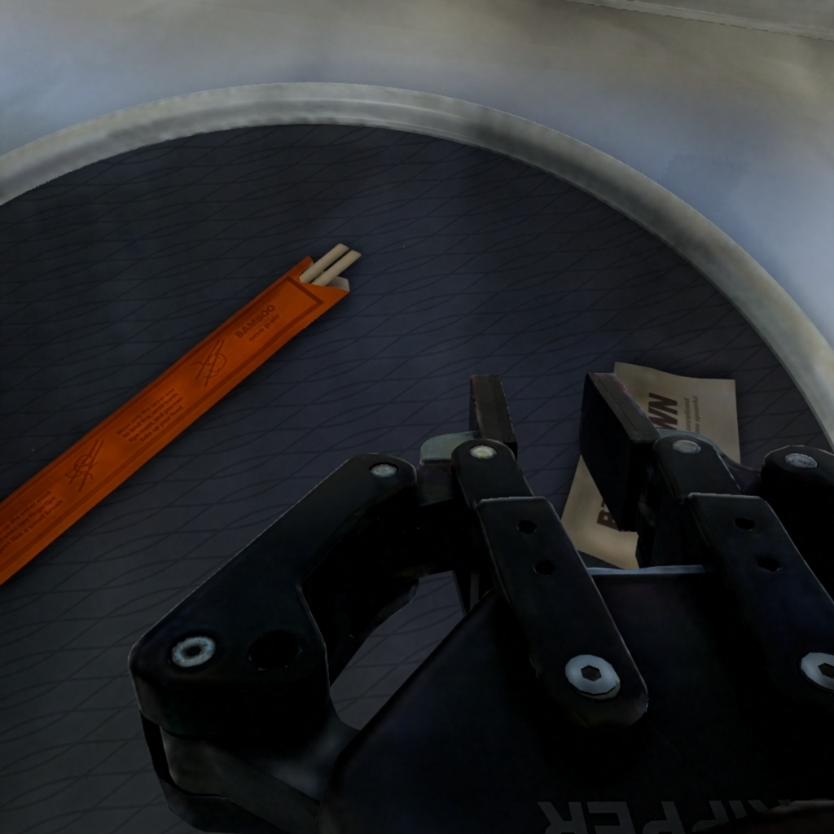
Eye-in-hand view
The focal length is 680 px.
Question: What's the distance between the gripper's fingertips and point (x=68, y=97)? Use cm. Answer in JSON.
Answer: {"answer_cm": 31.1}

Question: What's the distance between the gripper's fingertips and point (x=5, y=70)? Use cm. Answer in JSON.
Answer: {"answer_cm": 34.5}

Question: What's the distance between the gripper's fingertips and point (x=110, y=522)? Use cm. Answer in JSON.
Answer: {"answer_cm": 16.7}

